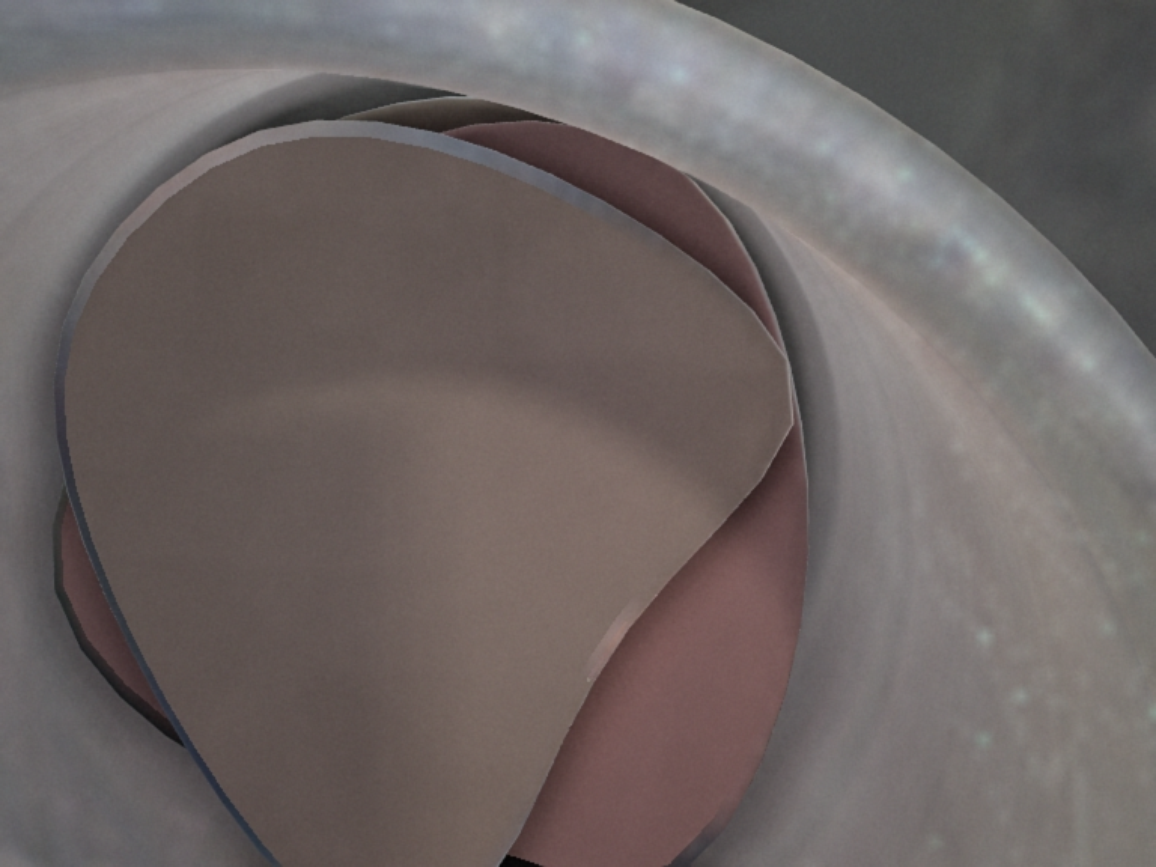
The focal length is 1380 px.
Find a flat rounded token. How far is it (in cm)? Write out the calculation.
Location: (392, 514)
Edges: (179, 735), (558, 177)
Size in pixels = sqrt((558 - 179)^2 + (735 - 177)^2) = 675 px
Real size: about 5.5 cm
Distance = focal length * real size / size in pixels = 1380 * 5.5 / 675 = 11.2 cm
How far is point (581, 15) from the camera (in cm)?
3.9
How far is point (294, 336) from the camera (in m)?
0.110
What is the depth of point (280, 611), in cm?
11.1
